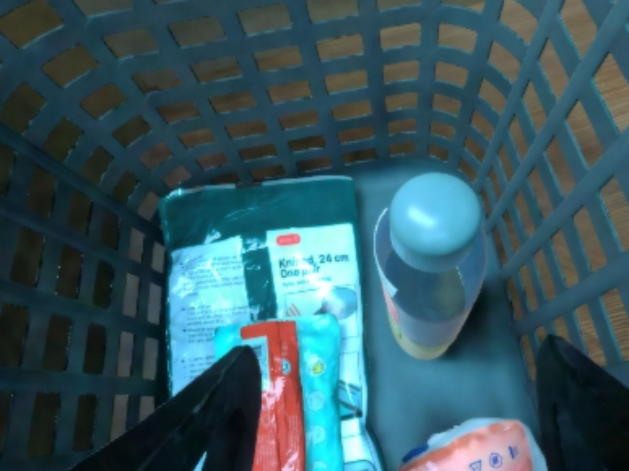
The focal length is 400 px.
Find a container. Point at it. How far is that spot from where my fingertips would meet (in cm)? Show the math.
Where the fingertips would meet: pixel (391, 360), depth ≈ 10.1 cm
Container: pixel (433, 311), depth ≈ 15.2 cm
Forward = object depth − fingertip depth = 15.2 − 10.1 = 5.1 cm
Right of the fingertips ≈ 1.8 cm
Down from the fingertips ≈ -0.4 cm
Total distance = √(forward² + right² + down²) = √(5.1² + 1.8² + (-0.4)²) = 5.4 cm
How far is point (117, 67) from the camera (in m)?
0.21
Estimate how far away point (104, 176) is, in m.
0.23
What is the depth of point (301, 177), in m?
0.31
